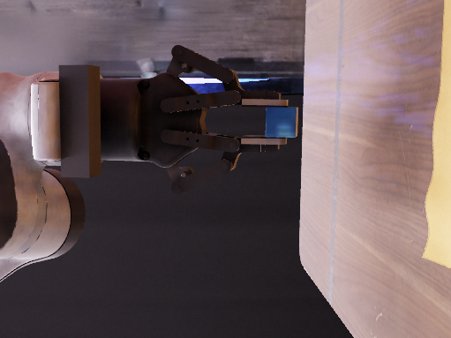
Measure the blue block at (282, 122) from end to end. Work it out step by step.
Physical size: about 2.7 cm
Edges: (265, 122), (298, 122)
Size in pixels = 298 - 265 = 33 px
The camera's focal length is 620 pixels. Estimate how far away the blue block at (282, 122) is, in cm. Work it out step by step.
Distance from the camera = focal length * physical size / size in pixels = 620 * 2.7 / 33 = 50.7 cm
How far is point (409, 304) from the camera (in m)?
0.52
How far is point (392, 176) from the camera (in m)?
0.56
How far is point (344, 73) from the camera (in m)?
0.73
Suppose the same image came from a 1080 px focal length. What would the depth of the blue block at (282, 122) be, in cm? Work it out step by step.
Distance from the camera = focal length * physical size / size in pixels = 1080 * 2.7 / 33 = 88.4 cm
